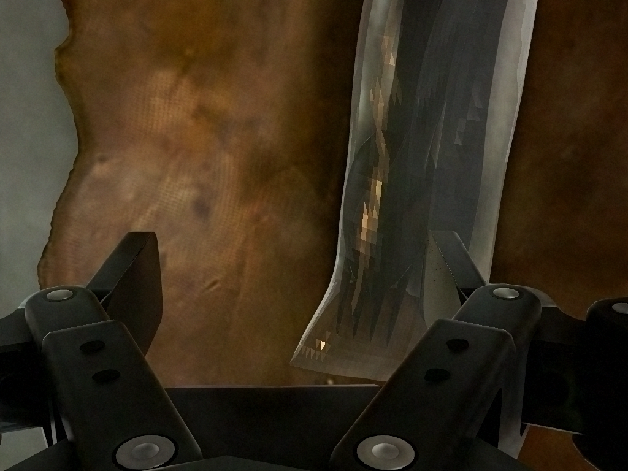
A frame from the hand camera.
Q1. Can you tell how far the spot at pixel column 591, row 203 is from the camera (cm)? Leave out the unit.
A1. 23.2

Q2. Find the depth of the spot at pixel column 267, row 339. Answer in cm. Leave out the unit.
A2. 24.2

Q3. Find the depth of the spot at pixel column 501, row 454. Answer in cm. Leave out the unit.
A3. 9.0

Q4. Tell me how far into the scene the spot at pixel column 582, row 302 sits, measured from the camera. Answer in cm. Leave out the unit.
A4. 23.3

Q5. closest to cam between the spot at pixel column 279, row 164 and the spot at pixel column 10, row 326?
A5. spot at pixel column 10, row 326

